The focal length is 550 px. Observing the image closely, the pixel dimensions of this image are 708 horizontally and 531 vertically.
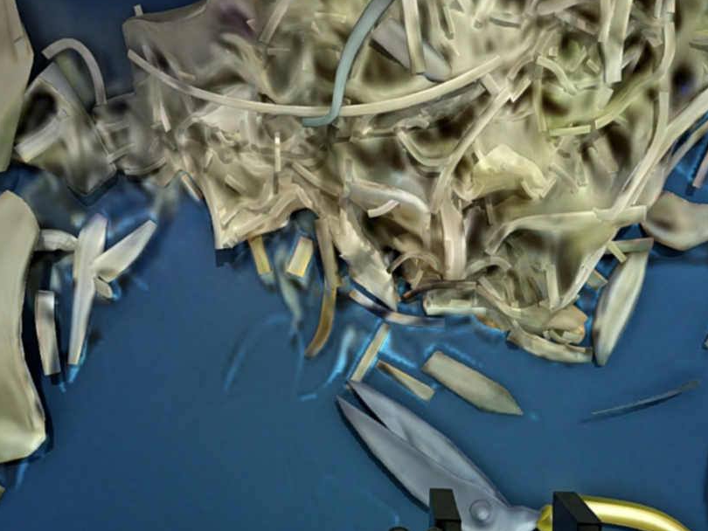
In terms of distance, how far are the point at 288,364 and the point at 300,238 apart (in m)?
0.065

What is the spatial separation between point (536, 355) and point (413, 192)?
104 mm

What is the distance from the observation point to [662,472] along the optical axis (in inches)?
10.26

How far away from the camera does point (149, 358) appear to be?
0.297 m

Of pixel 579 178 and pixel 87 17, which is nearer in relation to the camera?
pixel 579 178

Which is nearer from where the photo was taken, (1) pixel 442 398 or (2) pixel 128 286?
(1) pixel 442 398

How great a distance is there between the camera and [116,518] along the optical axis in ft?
0.961

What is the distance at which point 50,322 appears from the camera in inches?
11.55

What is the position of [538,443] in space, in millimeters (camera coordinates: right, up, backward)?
(91, -87, -269)

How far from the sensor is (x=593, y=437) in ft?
0.872

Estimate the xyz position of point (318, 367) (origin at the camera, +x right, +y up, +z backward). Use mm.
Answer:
(-18, -52, -285)

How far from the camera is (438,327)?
278 mm

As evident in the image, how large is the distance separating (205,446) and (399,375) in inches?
4.22

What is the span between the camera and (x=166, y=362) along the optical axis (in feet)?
0.970

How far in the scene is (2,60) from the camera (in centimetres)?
30.7

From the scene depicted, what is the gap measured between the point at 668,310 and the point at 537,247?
8.0 centimetres

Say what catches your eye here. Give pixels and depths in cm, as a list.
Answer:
- husk offcut (495,399): 27.0 cm

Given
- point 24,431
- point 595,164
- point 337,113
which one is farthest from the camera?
point 24,431
